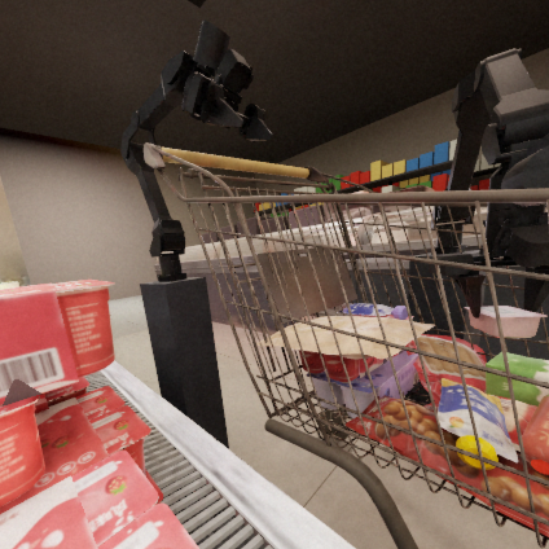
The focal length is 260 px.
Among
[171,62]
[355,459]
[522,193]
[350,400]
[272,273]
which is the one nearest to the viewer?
[522,193]

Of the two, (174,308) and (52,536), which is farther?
(174,308)

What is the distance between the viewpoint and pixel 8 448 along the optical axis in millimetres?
115

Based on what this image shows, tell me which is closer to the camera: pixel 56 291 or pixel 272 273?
pixel 56 291

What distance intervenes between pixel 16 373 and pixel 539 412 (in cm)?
50.0

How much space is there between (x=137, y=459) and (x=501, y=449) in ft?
1.21

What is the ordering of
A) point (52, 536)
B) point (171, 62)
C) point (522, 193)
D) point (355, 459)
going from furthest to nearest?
point (171, 62), point (355, 459), point (522, 193), point (52, 536)

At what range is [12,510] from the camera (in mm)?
110

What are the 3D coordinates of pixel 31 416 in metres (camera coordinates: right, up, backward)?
(-0.153, -0.090, -0.129)

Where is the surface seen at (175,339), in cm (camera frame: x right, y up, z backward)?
(-28.9, -19.9, -66.0)

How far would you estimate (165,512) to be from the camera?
0.371 ft

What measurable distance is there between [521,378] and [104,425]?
13.33 inches

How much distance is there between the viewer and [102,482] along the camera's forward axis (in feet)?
0.43

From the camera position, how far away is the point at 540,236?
356 mm

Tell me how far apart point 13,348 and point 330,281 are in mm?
574

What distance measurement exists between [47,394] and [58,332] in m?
0.17

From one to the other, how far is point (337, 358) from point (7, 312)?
409 millimetres

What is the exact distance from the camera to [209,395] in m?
0.74

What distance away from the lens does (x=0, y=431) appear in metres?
0.11

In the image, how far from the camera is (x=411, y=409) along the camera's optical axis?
1.107 feet

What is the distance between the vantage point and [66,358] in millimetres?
137

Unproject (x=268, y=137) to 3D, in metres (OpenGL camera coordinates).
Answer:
(-0.028, 0.255, -0.570)

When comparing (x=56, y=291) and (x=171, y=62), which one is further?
(x=171, y=62)
